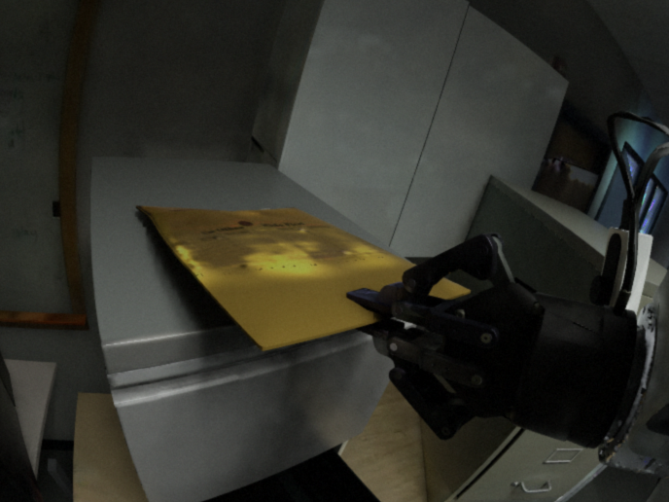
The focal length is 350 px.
Estimate the distance from the camera to the computer @ (3, 417). [millimeters] Just the number.

552

The cabinet door @ (347, 83): more than 1000 millimeters from the lens or not?

no

which one is more distant pixel (271, 214) or the yellow padded envelope @ (263, 288)

pixel (271, 214)

What is the distance between the camera and pixel (546, 412), in millimeters? Just the number.

129

depth from camera for pixel (77, 450)
[millimeters] Just the number.

621

Need to know if pixel (360, 292) is further from the camera than pixel (317, 378).

no

So how far away from us is pixel (148, 419) in this picture, in millimeters? Just the number.

257

Determine whether pixel (254, 354) is positioned at a distance of less than 190 millimeters from the camera.

no

